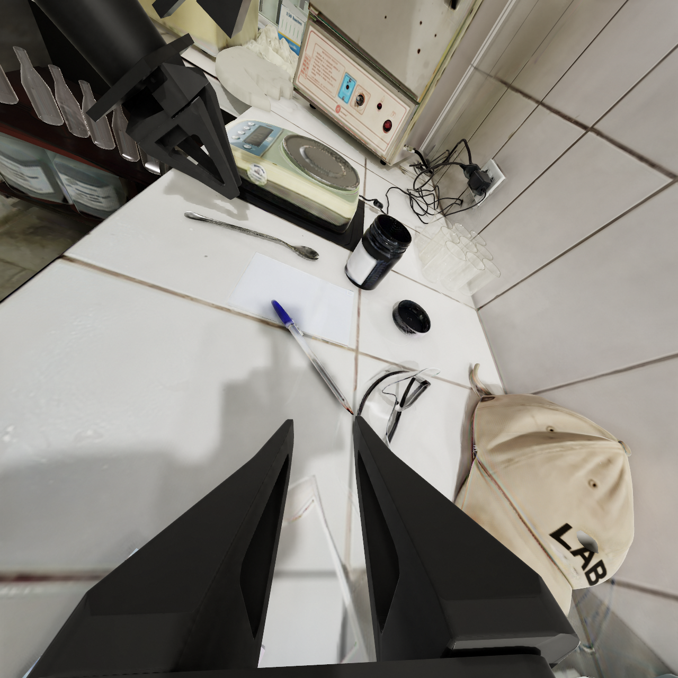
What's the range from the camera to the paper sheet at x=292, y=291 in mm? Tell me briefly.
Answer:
Roughly 295mm from the viewpoint.
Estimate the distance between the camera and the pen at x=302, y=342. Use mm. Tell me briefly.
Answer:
Roughly 254mm.
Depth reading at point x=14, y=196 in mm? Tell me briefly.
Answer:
Around 905mm.
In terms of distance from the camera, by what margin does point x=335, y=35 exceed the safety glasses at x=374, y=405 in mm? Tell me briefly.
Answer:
I'd say 315mm.
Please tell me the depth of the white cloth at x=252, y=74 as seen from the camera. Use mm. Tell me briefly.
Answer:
Its depth is about 570mm.
